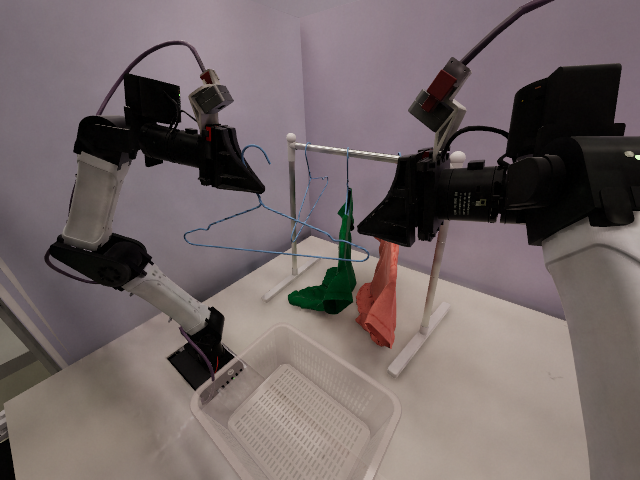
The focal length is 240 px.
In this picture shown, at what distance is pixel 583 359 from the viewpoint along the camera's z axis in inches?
5.30

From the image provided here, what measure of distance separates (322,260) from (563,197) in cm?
99.7

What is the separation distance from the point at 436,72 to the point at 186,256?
3.349ft

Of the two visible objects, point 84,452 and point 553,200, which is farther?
point 84,452

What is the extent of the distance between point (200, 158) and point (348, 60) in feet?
2.59

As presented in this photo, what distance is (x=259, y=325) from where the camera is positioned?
0.79m

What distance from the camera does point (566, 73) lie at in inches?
7.16

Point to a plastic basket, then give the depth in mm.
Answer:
(221, 411), 528 mm

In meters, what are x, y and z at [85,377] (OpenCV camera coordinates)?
(-0.617, 0.362, 0.633)

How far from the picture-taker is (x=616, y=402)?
0.11 m

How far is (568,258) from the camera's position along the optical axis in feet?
0.47

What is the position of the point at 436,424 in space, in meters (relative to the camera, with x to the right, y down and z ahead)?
(0.259, 0.410, 0.535)

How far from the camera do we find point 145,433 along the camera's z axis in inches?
20.46

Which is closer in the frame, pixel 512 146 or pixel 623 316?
pixel 623 316

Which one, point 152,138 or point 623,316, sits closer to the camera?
point 623,316

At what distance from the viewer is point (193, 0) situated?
26.07 inches

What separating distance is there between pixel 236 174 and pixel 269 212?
2.197ft

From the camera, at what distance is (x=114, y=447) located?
1.637 feet
